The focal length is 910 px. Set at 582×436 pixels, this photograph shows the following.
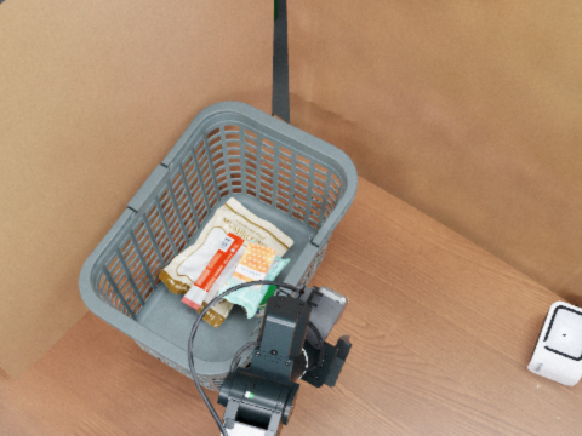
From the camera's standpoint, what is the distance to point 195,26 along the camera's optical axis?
1353mm

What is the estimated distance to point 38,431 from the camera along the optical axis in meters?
1.55

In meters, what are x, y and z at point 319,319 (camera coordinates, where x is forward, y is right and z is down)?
(1.196, 0.037, 0.133)

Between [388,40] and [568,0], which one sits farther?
[388,40]

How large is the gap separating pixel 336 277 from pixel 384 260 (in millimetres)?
97

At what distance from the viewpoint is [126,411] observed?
156.2 cm

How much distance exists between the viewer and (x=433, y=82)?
1441 mm

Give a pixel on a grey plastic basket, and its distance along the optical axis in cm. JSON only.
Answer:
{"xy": [163, 332], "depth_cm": 160.1}

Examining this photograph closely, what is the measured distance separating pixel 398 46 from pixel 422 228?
1.390 feet

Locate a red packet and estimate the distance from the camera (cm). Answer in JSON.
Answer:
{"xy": [226, 247], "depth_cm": 163.7}

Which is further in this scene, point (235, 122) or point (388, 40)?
point (235, 122)

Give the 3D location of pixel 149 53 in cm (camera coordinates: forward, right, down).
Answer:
(129.9, -20.1, -23.4)

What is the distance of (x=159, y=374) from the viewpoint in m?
1.59

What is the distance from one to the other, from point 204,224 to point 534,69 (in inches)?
26.92

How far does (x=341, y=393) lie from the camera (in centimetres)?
157.7

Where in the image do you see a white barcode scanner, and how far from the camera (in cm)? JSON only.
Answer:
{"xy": [558, 353], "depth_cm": 154.3}

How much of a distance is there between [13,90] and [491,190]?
32.34 inches

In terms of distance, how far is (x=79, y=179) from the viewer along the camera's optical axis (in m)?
1.35

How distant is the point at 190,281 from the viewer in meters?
1.61

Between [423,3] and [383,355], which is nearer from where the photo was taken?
[423,3]
